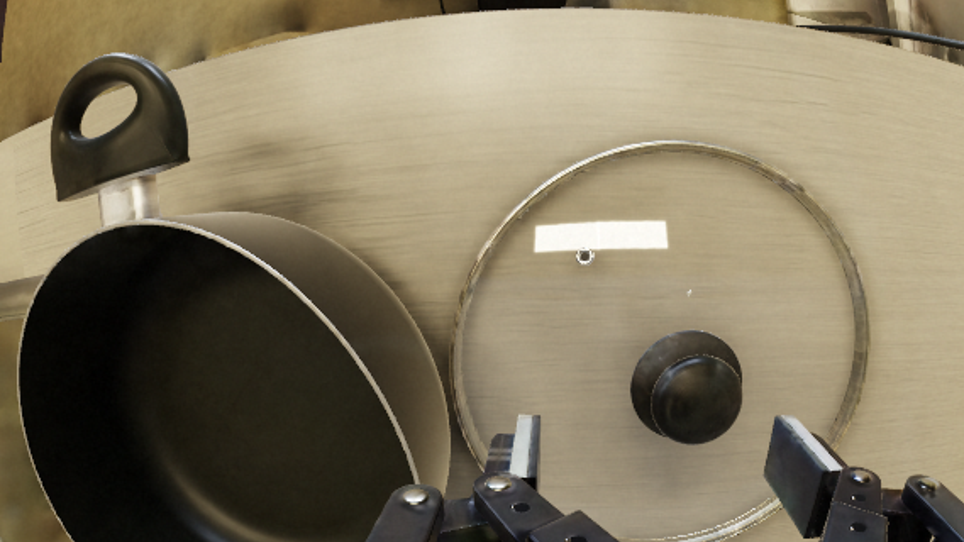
Right now, the black cooking pot seen at (183, 420) is 31.0 cm from the gripper tips.
Right now, the spot at pixel (56, 154) is 27.1 cm from the gripper tips.
The approach depth from the fingertips to the spot at pixel (283, 80) is about 12.4 cm.
The sideways and vertical offset from the gripper's axis to the spot at pixel (283, 80) is 18.3 cm left and 14.6 cm up.
